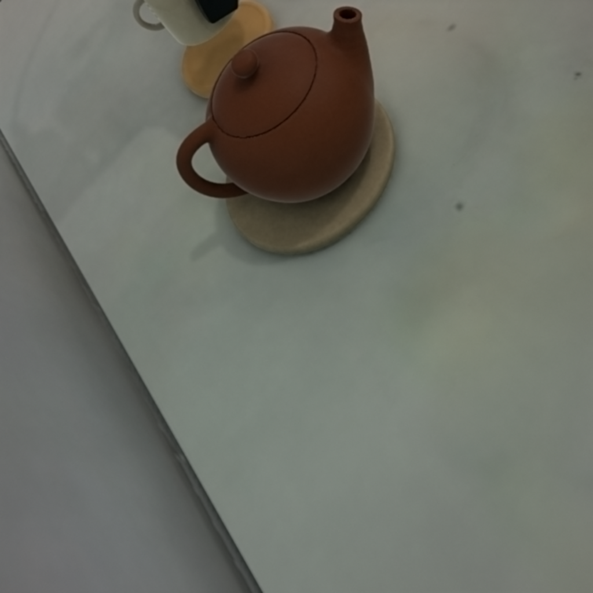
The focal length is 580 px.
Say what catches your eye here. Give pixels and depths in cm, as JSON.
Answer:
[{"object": "brown teapot", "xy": [335, 112], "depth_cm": 26.3}, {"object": "teapot lid", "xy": [265, 63], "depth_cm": 26.8}]

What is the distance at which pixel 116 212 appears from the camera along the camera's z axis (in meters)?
0.40

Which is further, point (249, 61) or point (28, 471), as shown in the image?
point (249, 61)

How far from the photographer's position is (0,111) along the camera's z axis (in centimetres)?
53.0

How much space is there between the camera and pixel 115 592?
0.685 feet

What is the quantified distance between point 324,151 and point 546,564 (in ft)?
0.63

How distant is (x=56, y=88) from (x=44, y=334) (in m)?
0.28

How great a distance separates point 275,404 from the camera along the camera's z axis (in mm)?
294

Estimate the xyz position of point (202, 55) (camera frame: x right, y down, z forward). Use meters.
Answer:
(-0.065, -0.167, 0.403)

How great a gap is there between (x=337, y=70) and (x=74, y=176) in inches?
10.14

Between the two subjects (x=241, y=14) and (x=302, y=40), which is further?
(x=241, y=14)

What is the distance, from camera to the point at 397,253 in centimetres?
28.9

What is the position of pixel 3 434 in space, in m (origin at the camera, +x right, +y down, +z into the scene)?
(-0.115, 0.054, 0.228)

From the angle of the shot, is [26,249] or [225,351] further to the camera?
[26,249]

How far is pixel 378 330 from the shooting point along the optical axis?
0.919 ft

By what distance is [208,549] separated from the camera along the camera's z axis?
0.27 meters

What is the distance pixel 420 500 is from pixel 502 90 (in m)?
0.20

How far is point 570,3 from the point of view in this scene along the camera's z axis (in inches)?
11.34
